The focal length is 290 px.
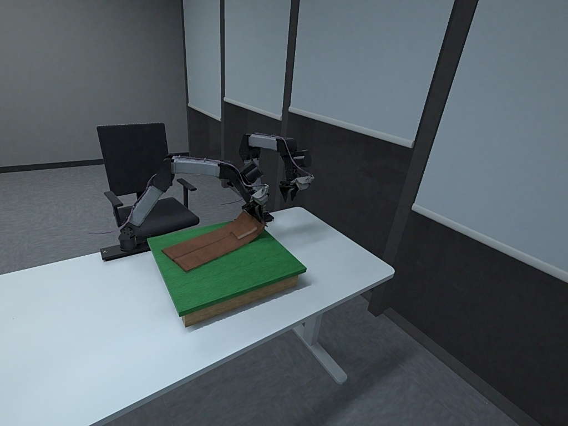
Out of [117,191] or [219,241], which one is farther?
[117,191]

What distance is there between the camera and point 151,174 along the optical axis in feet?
7.213

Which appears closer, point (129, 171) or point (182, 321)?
point (182, 321)

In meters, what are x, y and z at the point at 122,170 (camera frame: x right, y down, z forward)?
(-1.127, -0.300, 2.056)

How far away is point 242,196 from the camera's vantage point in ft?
3.938

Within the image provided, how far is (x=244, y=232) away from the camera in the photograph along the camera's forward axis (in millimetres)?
1265

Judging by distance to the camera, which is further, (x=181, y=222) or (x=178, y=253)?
(x=181, y=222)

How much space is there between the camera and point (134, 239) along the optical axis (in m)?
1.247

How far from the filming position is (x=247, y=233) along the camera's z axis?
1.264 metres

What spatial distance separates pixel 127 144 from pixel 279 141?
1310 millimetres

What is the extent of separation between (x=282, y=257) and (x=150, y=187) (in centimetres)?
58.1

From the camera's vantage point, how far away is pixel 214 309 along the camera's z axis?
38.85 inches

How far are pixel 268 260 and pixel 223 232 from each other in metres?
0.270

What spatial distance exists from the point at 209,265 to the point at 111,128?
4.682ft

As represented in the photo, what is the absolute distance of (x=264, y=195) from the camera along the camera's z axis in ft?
3.735

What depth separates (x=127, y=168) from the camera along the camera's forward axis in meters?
2.076

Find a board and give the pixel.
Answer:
(213, 282)

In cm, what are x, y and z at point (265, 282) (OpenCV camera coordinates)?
(-6.3, 24.3, 103.8)
